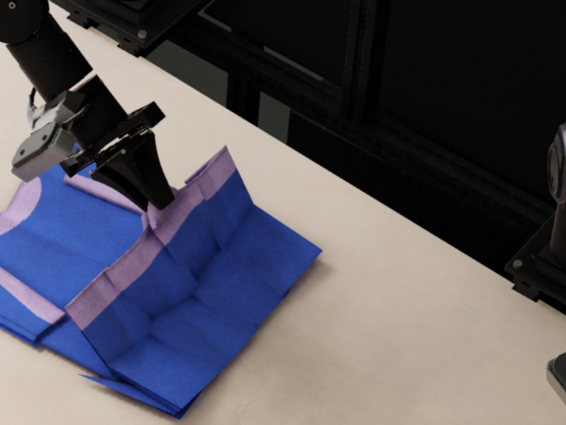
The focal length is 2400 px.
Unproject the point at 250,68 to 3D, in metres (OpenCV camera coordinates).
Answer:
(-0.036, -0.160, 2.664)

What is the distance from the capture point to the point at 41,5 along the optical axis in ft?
7.603

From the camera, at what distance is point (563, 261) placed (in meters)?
2.392

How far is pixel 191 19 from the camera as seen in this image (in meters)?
2.710

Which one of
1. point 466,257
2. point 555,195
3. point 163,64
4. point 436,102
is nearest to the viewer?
point 555,195

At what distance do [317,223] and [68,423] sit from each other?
366mm

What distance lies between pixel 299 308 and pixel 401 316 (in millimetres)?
103

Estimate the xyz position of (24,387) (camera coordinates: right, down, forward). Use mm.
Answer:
(-249, 169, 2316)

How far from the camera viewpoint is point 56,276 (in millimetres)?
2410

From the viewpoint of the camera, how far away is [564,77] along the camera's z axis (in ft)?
8.767

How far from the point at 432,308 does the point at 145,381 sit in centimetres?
31.2

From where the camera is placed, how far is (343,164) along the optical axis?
2.918 m

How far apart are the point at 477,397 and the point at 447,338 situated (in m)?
0.079

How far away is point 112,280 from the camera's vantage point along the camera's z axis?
7.679 feet

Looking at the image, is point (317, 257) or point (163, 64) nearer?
point (317, 257)

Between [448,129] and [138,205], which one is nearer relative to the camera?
[138,205]

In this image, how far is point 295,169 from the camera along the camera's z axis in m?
2.542
